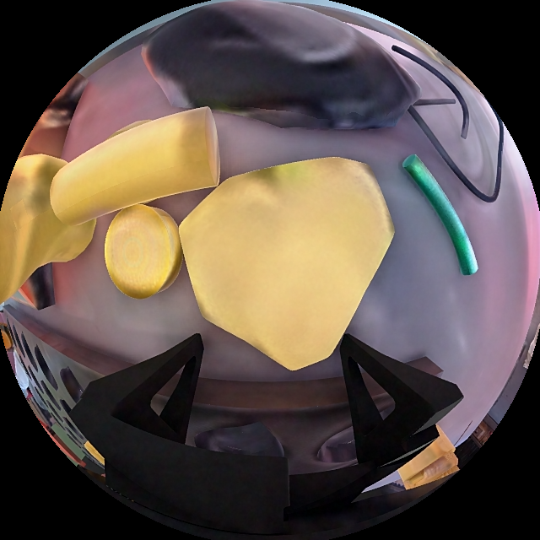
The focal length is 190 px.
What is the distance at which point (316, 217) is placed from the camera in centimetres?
8.5

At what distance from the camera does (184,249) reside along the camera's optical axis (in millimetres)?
89

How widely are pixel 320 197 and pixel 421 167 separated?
0.077 metres

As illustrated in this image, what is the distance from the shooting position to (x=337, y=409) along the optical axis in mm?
89

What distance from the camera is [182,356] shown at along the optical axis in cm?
8.2

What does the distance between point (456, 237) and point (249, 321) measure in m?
0.156

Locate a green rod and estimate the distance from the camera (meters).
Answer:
(419, 178), 0.085 meters

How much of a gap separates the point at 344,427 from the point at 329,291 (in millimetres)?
100

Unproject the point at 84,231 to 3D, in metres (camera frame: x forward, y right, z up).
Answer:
(0.092, -0.139, 0.029)

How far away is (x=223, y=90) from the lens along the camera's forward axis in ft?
0.239

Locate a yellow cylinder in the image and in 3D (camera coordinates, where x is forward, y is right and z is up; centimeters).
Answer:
(97, 180), at (5.1, -7.4, 3.8)

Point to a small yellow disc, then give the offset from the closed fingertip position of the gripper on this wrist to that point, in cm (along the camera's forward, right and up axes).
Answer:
[137, 250], offset (-2.1, -7.6, 5.7)

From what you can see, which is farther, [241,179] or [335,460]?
[335,460]

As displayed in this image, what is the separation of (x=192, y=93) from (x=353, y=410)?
21.0cm

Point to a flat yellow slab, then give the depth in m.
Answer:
(312,262), 0.089 m

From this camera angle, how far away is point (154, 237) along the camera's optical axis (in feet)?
0.289

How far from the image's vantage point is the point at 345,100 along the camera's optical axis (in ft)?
0.224

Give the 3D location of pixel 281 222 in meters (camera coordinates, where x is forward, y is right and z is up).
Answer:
(0.086, 0.005, 0.022)

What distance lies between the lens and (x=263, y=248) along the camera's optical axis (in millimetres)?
88

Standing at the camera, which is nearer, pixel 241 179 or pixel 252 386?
pixel 241 179
